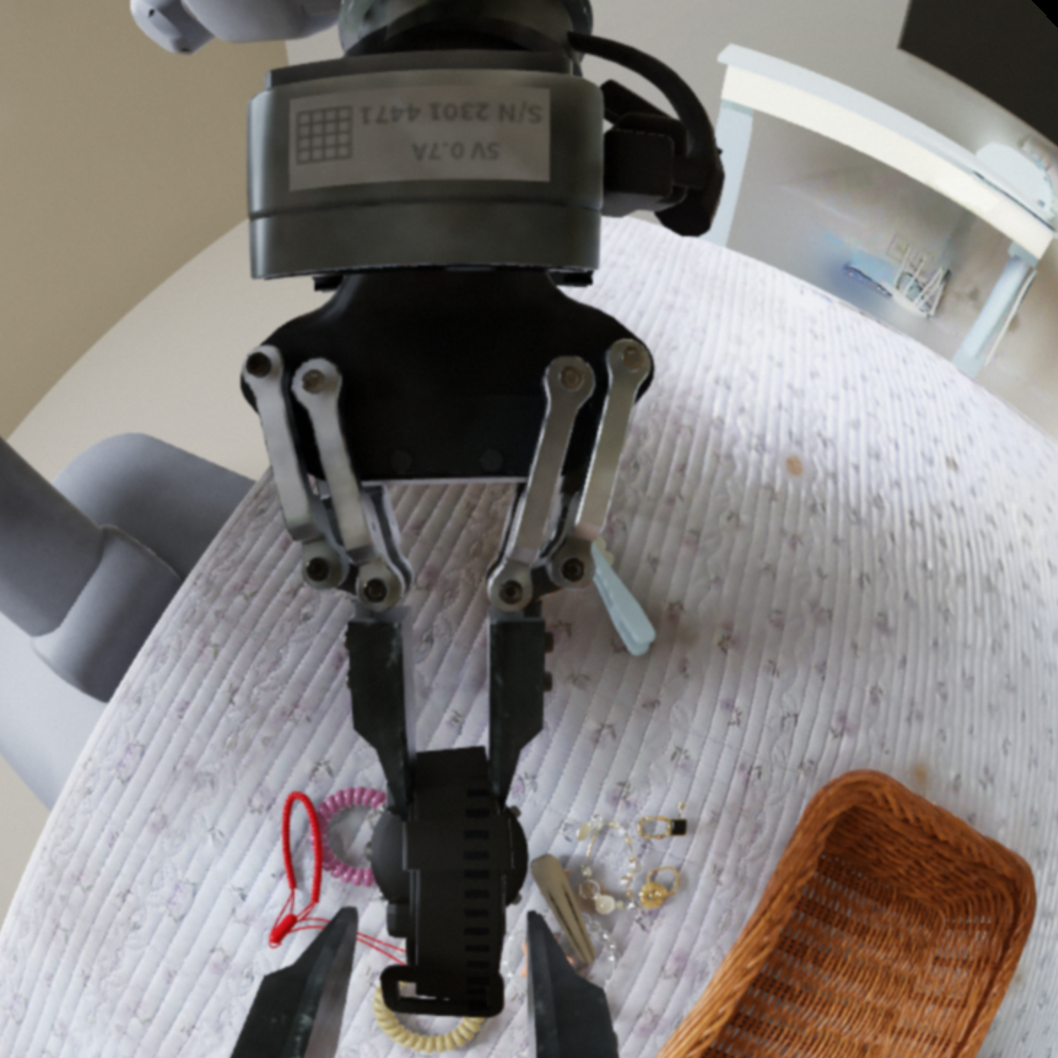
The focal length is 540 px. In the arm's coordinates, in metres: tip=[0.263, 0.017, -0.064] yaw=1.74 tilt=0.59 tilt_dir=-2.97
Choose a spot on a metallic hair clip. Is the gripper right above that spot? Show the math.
Metallic hair clip: at (554, 889)
Going straight down, the gripper lands at: (444, 906)
Error right in the image ≈ 0.046 m
Error up in the image ≈ -0.009 m, ignoring height (the point only appears above the landing spot because of the viewpoint)
Image right, in the arm's axes = (cos(yaw), sin(yaw)) = (cos(1.74), sin(1.74)) = (-0.168, 0.986)
Image up, in the arm's axes = (-sin(yaw), cos(yaw)) = (-0.986, -0.168)
Move = error right · image right + error up · image up = 0.046 · (-0.168, 0.986) + (-0.009) · (-0.986, -0.168) = (0.001, 0.047) m
New position = tip + move = (0.263, 0.017) + (0.001, 0.047) = (0.264, 0.064) m
Distance to move = √(0.001² + 0.047²) = 0.047 m
Lined up (within 0.02 m)? 0.047 ≥ 0.02, so no
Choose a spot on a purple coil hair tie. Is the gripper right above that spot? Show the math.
Purple coil hair tie: at (365, 794)
Going straight down, the gripper lands at: (444, 906)
Error right in the image ≈ -0.046 m
Error up in the image ≈ 0.038 m
Image right, in the arm's axes = (cos(yaw), sin(yaw)) = (cos(1.74), sin(1.74)) = (-0.168, 0.986)
Image up, in the arm's axes = (-sin(yaw), cos(yaw)) = (-0.986, -0.168)
Move = error right · image right + error up · image up = -0.046 · (-0.168, 0.986) + 0.038 · (-0.986, -0.168) = (-0.030, -0.052) m
New position = tip + move = (0.263, 0.017) + (-0.030, -0.052) = (0.233, -0.035) m
Distance to move = √((-0.030)² + (-0.052)²) = 0.060 m
Lined up (within 0.02 m)? 0.060 ≥ 0.02, so no
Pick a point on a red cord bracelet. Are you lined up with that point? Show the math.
Red cord bracelet: at (284, 926)
Going straight down, the gripper lands at: (444, 906)
Error right in the image ≈ -0.084 m
Error up in the image ≈ -0.035 m
Image right, in the arm's axes = (cos(yaw), sin(yaw)) = (cos(1.74), sin(1.74)) = (-0.168, 0.986)
Image up, in the arm's axes = (-sin(yaw), cos(yaw)) = (-0.986, -0.168)
Move = error right · image right + error up · image up = -0.084 · (-0.168, 0.986) + (-0.035) · (-0.986, -0.168) = (0.049, -0.077) m
New position = tip + move = (0.263, 0.017) + (0.049, -0.077) = (0.312, -0.060) m
Distance to move = √(0.049² + (-0.077)²) = 0.091 m
Lined up (within 0.02 m)? 0.091 ≥ 0.02, so no
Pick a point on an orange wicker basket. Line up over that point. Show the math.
Orange wicker basket: at (864, 829)
Going straight down, the gripper lands at: (444, 906)
Error right in the image ≈ 0.215 m
Error up in the image ≈ -0.004 m
Image right, in the arm's axes = (cos(yaw), sin(yaw)) = (cos(1.74), sin(1.74)) = (-0.168, 0.986)
Image up, in the arm's axes = (-sin(yaw), cos(yaw)) = (-0.986, -0.168)
Move = error right · image right + error up · image up = 0.215 · (-0.168, 0.986) + (-0.004) · (-0.986, -0.168) = (-0.032, 0.213) m
New position = tip + move = (0.263, 0.017) + (-0.032, 0.213) = (0.231, 0.230) m
Distance to move = √((-0.032)² + 0.213²) = 0.215 m
Already lined up (within 0.02 m)? 0.215 ≥ 0.02, so no
